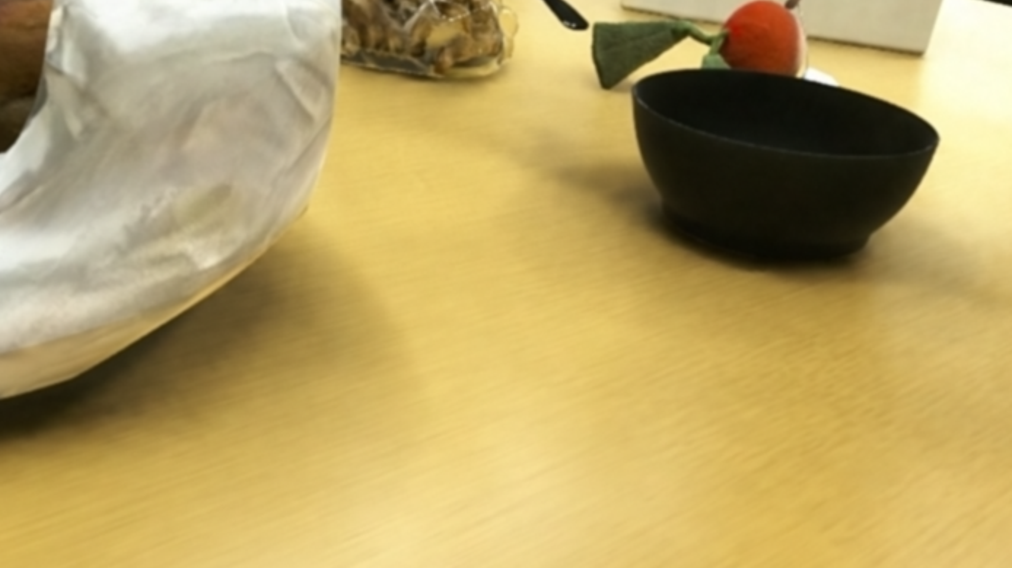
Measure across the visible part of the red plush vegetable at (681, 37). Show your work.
Real size ≈ 17.4 cm
Edge pixels: (592, 40), (806, 35)
Size in pixels = √((806 − 592)² + (40 − 35)²) = 214 px
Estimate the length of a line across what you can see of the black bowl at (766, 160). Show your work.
Real size ≈ 14.8 cm
Edge pixels: (637, 143), (917, 190)
Size in pixels = √((917 − 637)² + (190 − 143)²) = 284 px
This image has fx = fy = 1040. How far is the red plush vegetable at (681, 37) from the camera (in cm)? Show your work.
Distance from the camera = focal length × real size / size in pixels = 1040 × 17.4 / 214 = 84.6 cm
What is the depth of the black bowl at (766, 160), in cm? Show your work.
Distance from the camera = focal length × real size / size in pixels = 1040 × 14.8 / 284 = 54.2 cm
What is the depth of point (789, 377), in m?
0.431
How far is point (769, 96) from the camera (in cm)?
65.9
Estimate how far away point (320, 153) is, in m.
0.392
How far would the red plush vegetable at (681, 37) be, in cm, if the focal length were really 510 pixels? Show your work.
Distance from the camera = focal length × real size / size in pixels = 510 × 17.4 / 214 = 41.5 cm
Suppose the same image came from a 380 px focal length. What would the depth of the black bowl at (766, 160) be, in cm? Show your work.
Distance from the camera = focal length × real size / size in pixels = 380 × 14.8 / 284 = 19.8 cm
